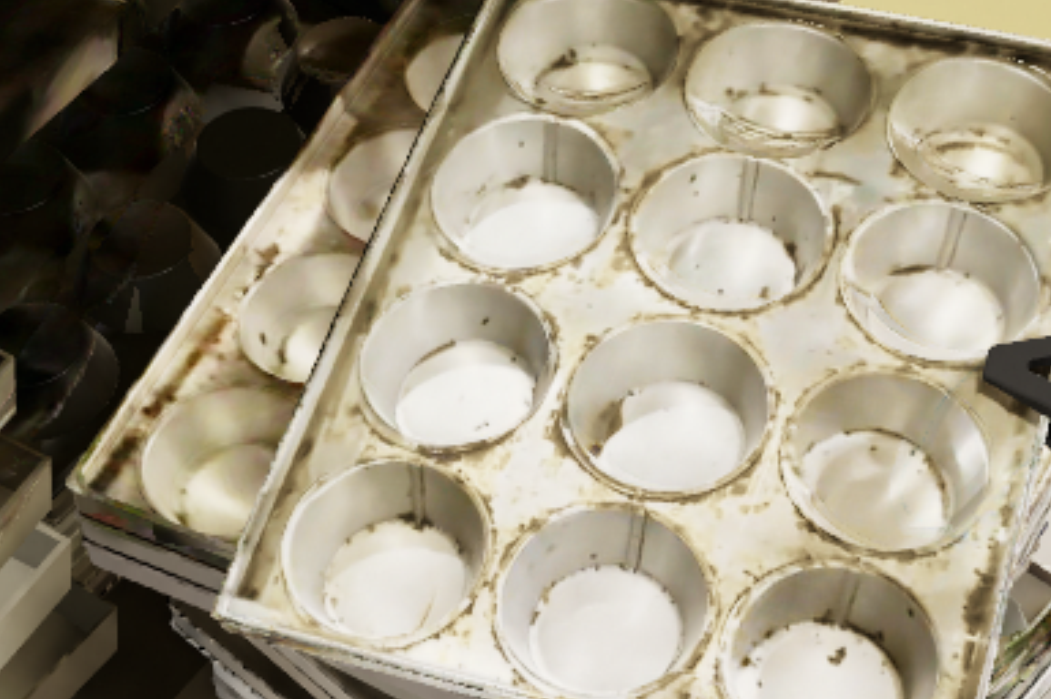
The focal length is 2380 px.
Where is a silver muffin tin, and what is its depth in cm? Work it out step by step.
Position in the image: (566, 495)
Endpoints: (358, 265), (1045, 437)
Size in pixels = √((1045 - 358)² + (437 - 265)²) = 708 px
Real size ≈ 26.8 cm
Depth = focal length · real size / size in pixels = 2380 · 26.8 / 708 = 90.1 cm
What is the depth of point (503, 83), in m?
0.98
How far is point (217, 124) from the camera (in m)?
1.20
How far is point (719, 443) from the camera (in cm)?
89.9
